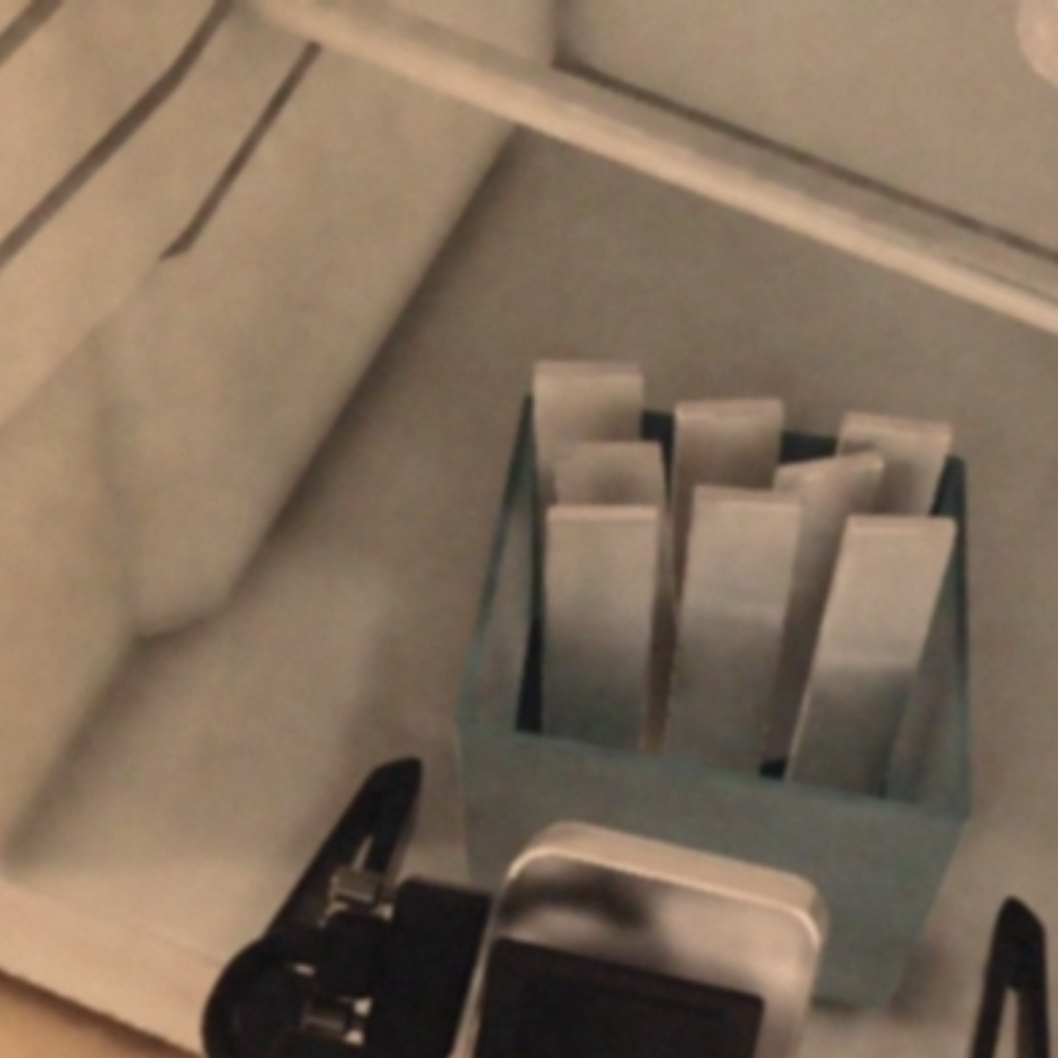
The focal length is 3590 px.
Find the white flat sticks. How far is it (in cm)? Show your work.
Location: (800, 646)
Opposite edges: (539, 541), (930, 613)
Size in pixels = √((930 − 539)² + (613 − 541)²) = 398 px
True size ≈ 6.4 cm
Depth = focal length × true size ÷ size in pixels = 3590 × 6.4 ÷ 398 = 57.7 cm
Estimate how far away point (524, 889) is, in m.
0.47
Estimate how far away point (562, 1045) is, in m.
0.46
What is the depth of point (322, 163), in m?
0.61
